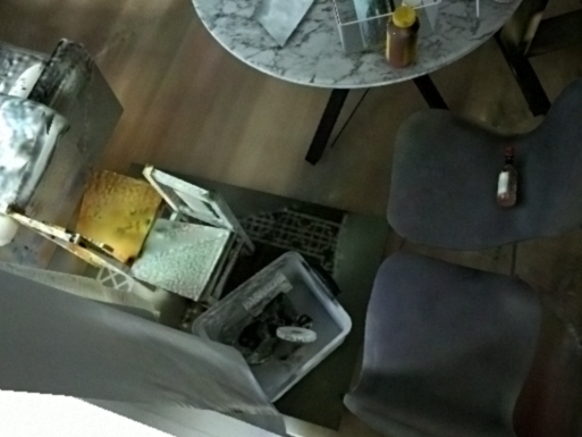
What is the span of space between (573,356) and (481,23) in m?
1.144

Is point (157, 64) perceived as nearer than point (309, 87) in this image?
No

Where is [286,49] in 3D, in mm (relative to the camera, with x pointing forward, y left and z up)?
(1463, 12, 467)

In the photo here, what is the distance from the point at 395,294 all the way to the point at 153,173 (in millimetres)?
811

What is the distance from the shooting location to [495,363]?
136.6 cm

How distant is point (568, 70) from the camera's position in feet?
7.039

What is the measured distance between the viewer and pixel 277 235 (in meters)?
2.061

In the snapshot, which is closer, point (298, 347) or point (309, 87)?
point (298, 347)

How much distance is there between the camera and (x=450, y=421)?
4.157ft

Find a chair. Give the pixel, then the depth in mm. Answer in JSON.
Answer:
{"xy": [437, 327], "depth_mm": 1423}

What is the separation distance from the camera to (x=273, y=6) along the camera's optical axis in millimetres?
1509

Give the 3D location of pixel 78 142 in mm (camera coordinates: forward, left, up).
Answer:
(2033, 807, 289)

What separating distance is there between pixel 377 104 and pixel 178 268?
107.7 centimetres

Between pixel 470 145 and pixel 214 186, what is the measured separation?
103.8 cm

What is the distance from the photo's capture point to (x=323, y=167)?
2.147 meters

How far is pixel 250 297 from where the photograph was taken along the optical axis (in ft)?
5.998

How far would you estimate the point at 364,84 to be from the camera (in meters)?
1.392

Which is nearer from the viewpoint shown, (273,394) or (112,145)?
(273,394)
